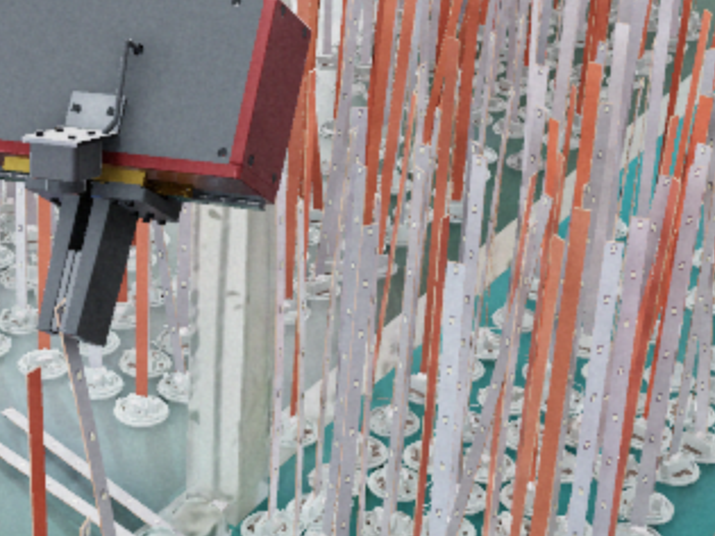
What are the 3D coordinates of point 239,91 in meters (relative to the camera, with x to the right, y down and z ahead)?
(-0.051, -0.075, 0.744)

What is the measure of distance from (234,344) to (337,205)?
40.9cm

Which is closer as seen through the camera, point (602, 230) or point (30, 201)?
point (602, 230)

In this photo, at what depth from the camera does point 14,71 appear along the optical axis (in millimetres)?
785

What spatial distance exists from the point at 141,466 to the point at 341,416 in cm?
20.2

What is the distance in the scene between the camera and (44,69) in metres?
0.78

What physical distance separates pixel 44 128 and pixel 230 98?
0.296 feet

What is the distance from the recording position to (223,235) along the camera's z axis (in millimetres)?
1131

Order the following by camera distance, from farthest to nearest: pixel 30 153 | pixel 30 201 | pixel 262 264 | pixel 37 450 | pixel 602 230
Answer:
1. pixel 30 201
2. pixel 602 230
3. pixel 262 264
4. pixel 37 450
5. pixel 30 153

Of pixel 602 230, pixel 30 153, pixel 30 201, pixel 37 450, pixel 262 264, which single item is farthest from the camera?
pixel 30 201

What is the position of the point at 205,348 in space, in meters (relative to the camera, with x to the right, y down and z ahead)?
(-0.103, 0.054, 1.175)

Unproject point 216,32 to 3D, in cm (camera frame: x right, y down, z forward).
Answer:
(-6.1, -10.2, 75.5)

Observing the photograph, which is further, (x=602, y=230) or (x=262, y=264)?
(x=602, y=230)

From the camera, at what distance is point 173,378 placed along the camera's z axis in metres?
1.39

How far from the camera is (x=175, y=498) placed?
1.25 metres

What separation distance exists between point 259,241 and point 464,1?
2.127 ft

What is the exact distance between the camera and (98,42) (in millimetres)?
774

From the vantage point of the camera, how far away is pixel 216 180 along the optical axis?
747mm

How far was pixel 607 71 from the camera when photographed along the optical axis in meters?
2.09

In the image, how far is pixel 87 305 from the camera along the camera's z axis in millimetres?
757

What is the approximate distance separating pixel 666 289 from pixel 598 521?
0.773ft

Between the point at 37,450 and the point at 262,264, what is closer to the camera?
the point at 37,450

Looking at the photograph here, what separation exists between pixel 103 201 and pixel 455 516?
481 millimetres
